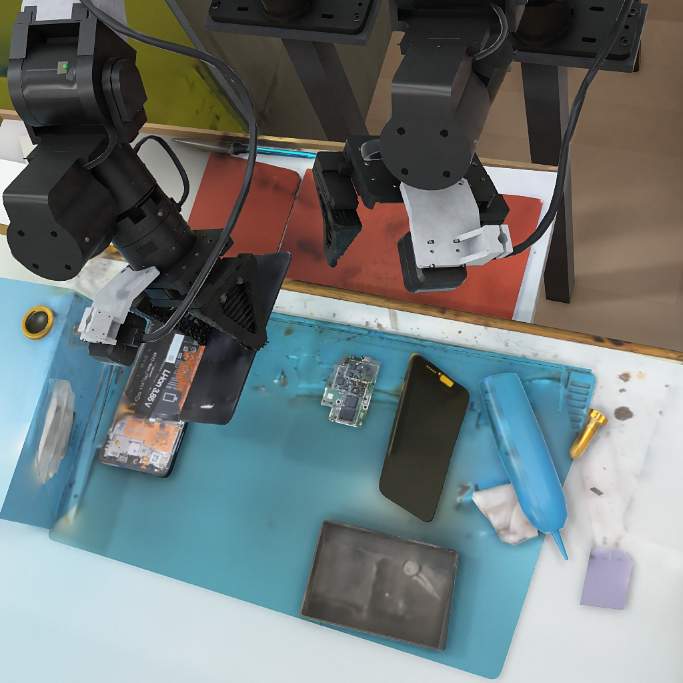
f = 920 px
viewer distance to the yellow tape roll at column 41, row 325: 87.2 cm
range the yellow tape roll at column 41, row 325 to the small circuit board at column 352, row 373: 29.8 cm
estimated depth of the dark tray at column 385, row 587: 78.8 cm
